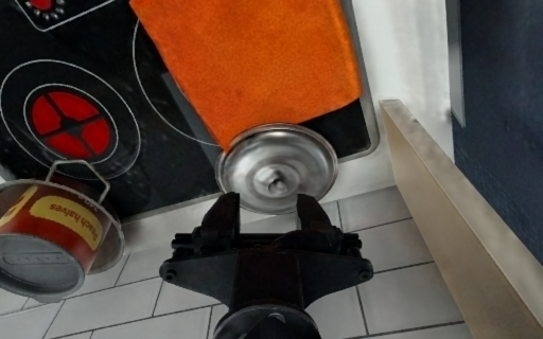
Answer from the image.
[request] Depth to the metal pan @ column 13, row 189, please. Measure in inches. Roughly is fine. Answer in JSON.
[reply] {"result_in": 9}
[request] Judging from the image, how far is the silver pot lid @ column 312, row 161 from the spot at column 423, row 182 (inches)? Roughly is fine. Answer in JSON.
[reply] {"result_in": 3}
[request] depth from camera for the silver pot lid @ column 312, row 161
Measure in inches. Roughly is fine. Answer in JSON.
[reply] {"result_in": 9}
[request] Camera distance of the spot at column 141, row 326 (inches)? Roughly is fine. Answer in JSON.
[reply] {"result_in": 9}
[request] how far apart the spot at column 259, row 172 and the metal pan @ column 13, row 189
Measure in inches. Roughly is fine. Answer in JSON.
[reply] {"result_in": 7}
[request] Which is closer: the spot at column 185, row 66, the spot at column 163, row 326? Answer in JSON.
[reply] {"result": "spot at column 185, row 66"}
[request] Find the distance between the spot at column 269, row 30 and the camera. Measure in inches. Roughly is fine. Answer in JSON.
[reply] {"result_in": 7}
